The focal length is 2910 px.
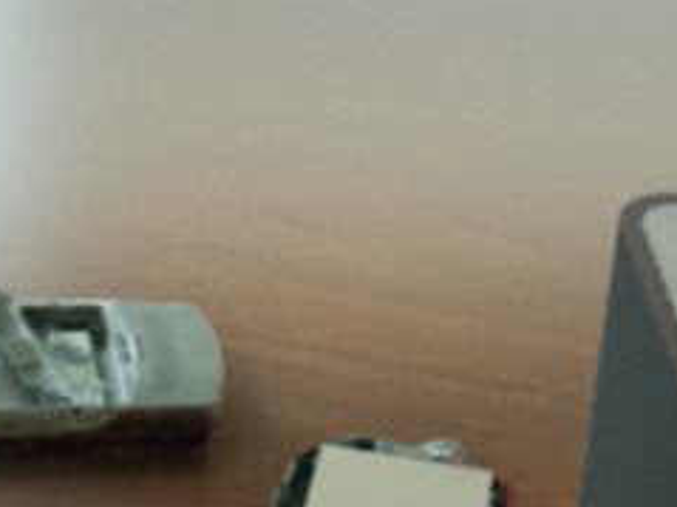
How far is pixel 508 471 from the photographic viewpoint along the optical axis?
2.290 ft

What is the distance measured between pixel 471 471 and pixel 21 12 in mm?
277

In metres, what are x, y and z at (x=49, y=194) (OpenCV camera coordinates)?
(-0.078, -0.016, 0.789)

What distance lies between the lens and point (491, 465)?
699 millimetres

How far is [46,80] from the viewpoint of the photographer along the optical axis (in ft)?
2.769

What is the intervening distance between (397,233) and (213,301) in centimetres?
6.4

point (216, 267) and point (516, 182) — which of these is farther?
point (516, 182)

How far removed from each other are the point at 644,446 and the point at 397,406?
270mm

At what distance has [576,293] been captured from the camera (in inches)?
30.36

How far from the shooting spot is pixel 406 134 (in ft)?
2.746

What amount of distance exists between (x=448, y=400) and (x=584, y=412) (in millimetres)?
34

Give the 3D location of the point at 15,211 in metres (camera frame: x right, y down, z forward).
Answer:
(-0.086, -0.011, 0.780)

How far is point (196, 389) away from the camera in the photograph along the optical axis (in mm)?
687

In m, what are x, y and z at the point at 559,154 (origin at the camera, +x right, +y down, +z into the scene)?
(0.063, -0.028, 0.836)

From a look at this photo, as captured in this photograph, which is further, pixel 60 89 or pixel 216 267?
pixel 60 89

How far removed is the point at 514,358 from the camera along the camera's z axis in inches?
29.18

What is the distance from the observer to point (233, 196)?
2.615ft

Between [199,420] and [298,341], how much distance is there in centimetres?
6.2

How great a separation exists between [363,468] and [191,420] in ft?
0.151

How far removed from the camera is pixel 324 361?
732 mm
